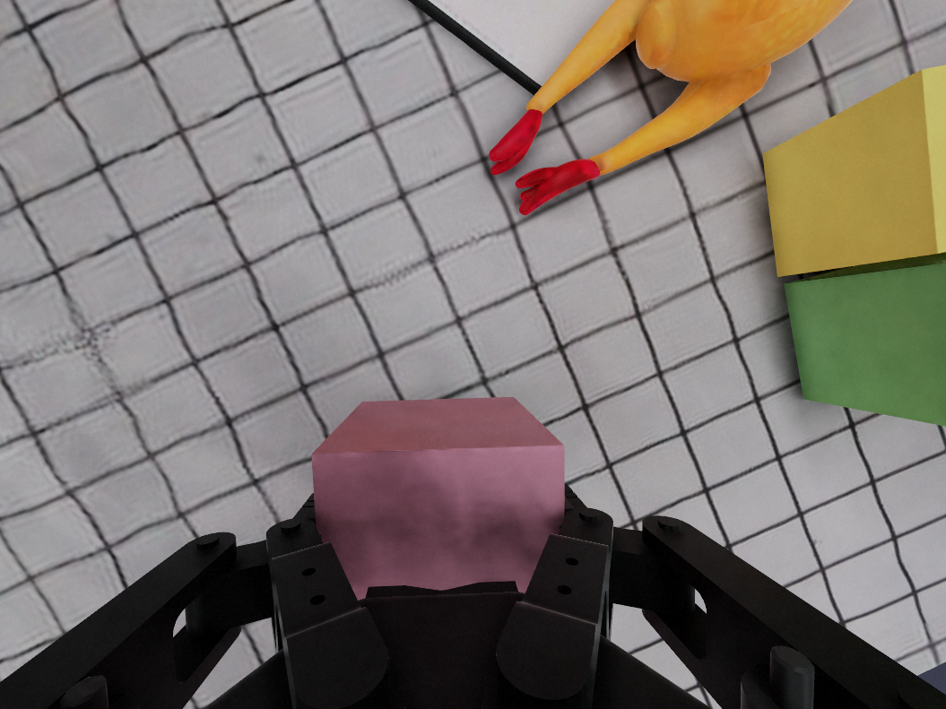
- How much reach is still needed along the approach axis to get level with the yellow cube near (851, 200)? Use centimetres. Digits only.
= 3.5
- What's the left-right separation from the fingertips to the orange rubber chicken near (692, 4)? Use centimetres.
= 10.9 to the right
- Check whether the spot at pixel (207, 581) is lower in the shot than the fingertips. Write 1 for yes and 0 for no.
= 1
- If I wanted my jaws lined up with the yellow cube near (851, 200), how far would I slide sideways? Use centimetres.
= 19.1 to the right
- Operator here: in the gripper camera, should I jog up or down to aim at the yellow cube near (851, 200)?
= up
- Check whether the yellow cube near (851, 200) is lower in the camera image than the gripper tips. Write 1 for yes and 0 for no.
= 0
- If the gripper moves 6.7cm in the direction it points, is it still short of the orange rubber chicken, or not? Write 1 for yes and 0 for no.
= 0
